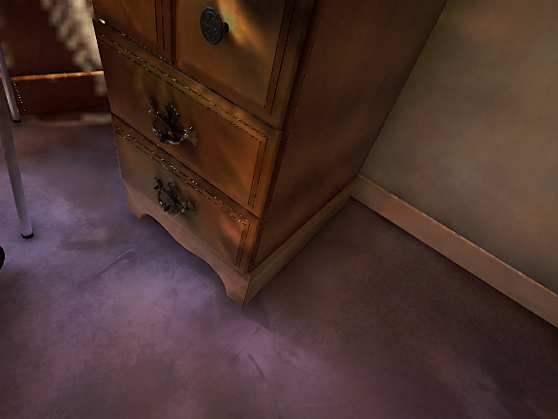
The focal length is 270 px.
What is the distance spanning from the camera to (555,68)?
510 millimetres

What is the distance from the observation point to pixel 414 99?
711mm

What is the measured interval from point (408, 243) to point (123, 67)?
0.861 metres

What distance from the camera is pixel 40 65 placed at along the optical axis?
86.5cm

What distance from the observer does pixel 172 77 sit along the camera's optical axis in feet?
1.248

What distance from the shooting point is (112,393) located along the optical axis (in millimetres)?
454

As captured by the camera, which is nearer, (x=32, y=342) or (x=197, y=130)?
(x=197, y=130)

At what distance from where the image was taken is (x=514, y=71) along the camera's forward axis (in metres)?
0.554

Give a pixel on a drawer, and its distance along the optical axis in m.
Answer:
(198, 143), 0.404 m

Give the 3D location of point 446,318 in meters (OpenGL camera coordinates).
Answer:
(0.459, -0.296, -0.669)

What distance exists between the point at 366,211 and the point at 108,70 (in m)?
0.789

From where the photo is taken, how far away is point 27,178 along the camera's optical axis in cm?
72.9

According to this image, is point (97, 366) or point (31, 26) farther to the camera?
point (31, 26)

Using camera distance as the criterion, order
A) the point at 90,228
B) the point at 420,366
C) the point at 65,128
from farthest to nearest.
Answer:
the point at 65,128 → the point at 90,228 → the point at 420,366

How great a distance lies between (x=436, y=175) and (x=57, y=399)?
955mm

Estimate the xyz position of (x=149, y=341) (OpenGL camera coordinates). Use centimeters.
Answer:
(-22.7, -24.0, -51.4)

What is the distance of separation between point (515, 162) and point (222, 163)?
0.739 meters

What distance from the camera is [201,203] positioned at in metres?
0.478
